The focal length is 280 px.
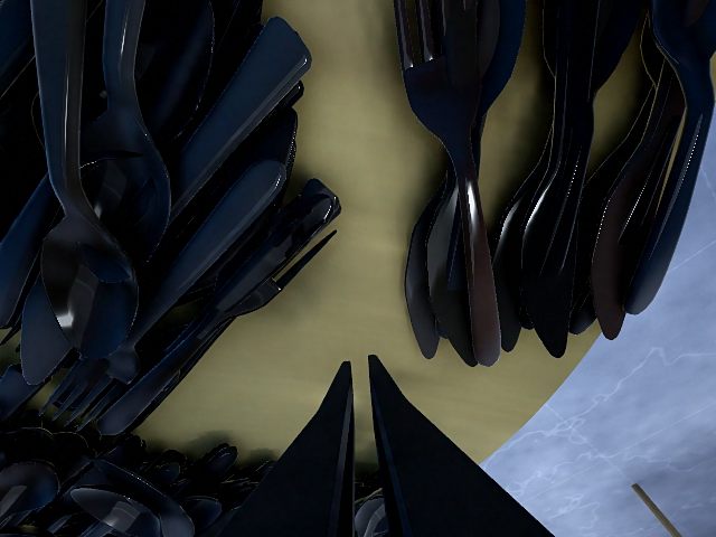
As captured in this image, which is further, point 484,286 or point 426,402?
point 426,402

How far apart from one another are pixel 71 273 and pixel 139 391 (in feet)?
0.187

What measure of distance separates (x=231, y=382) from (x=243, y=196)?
3.89 inches

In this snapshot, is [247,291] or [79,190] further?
[247,291]

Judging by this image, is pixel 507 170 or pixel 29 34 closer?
pixel 29 34

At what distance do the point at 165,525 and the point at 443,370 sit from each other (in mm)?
172

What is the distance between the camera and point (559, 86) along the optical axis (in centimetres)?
8.1

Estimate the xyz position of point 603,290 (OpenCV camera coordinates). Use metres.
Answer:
(0.101, 0.009, 0.115)

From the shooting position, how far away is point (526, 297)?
0.110 m

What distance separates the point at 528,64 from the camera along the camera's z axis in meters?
0.090

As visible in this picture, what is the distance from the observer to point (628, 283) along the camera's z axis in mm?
114

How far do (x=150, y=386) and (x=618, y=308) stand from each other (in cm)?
19.9

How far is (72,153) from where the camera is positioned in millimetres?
67

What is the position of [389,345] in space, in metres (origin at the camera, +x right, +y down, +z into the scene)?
(0.015, 0.037, 0.135)

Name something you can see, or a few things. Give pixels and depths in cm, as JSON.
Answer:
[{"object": "black plastic utensil", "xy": [457, 319], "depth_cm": 11.8}]

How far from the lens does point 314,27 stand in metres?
0.084

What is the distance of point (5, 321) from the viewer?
10.2 centimetres

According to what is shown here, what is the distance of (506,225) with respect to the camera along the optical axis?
0.347ft
